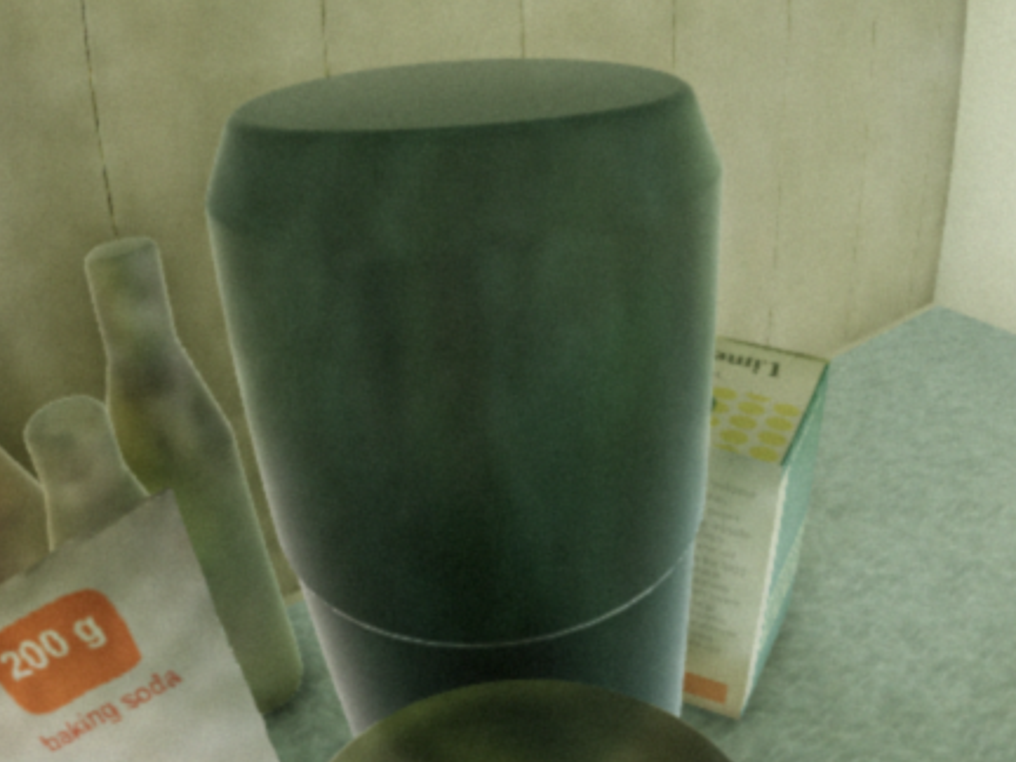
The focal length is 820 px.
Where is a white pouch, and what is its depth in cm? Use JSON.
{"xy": [132, 659], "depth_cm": 14.2}
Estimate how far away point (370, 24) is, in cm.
26.0
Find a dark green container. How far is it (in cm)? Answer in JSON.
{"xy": [546, 480], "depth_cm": 11.3}
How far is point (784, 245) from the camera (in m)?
0.451
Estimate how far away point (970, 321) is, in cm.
56.7
